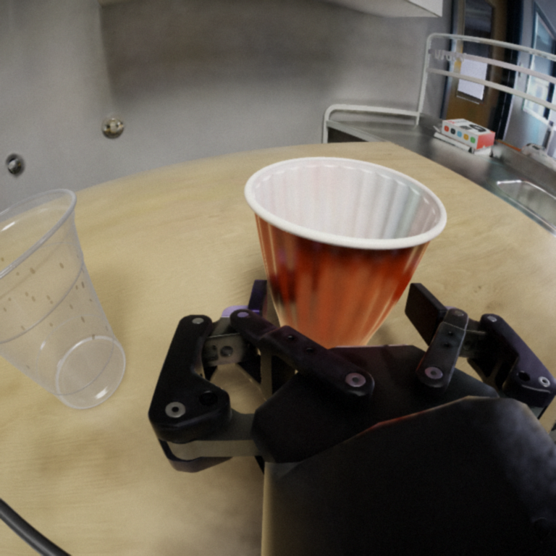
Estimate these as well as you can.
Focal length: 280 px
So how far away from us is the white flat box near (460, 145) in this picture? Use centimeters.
I'd estimate 77.2cm.

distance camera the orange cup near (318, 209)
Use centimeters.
Depth: 18.3cm.

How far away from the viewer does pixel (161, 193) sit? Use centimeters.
It's roughly 39.5cm from the lens.

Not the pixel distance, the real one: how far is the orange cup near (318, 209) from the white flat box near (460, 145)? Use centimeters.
Estimated: 96.3cm.

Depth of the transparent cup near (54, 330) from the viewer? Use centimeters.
Estimated at 10.2cm.

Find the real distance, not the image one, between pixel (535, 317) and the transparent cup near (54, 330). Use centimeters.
My estimate is 38.2cm.

